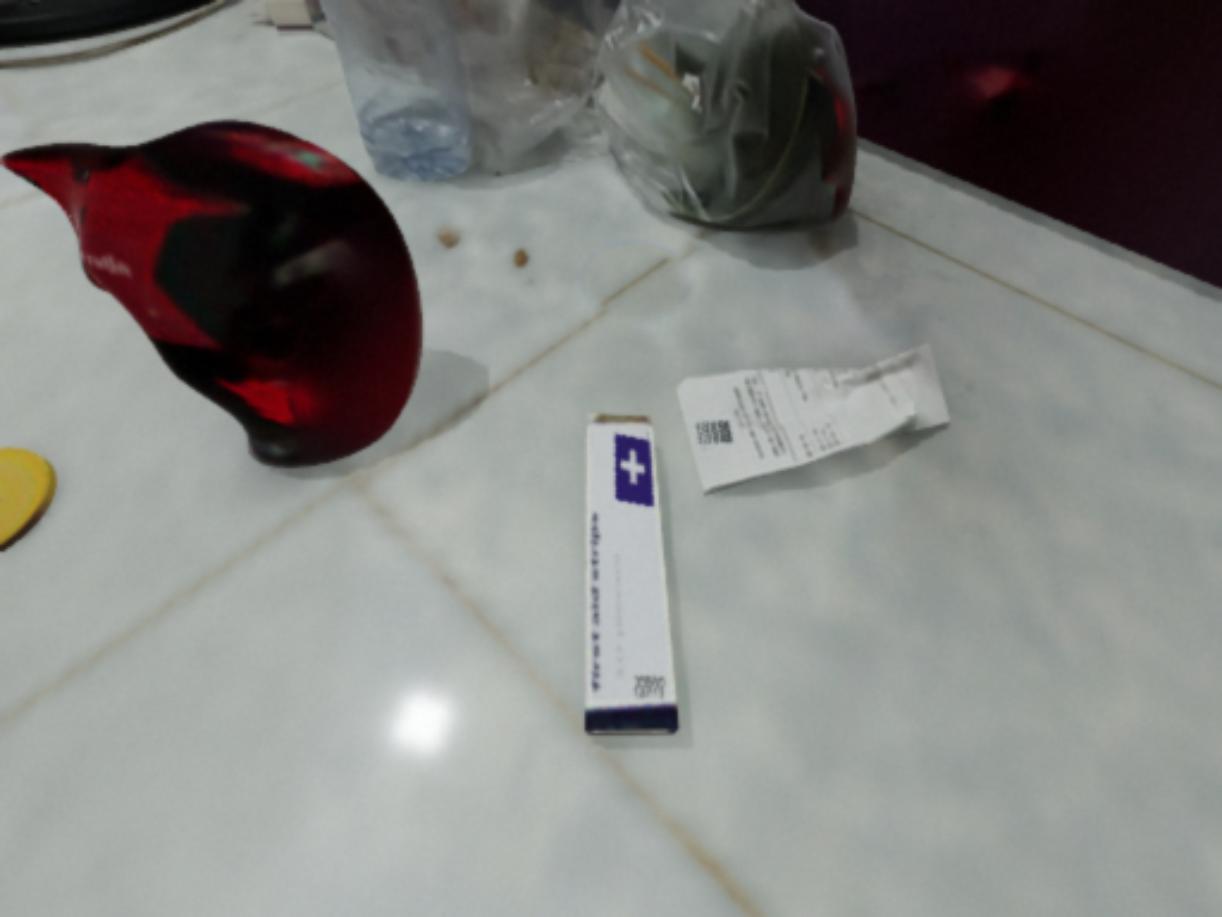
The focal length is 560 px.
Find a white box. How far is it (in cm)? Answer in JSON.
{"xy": [614, 679], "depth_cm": 21.4}
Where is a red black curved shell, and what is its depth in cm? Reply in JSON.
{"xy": [199, 225], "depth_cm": 21.5}
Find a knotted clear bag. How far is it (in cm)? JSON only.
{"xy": [784, 146], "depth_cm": 32.1}
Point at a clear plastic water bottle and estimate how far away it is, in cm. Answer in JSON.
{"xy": [409, 113], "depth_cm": 40.1}
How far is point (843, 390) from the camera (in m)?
0.297
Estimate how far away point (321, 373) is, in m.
0.253
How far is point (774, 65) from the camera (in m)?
0.307
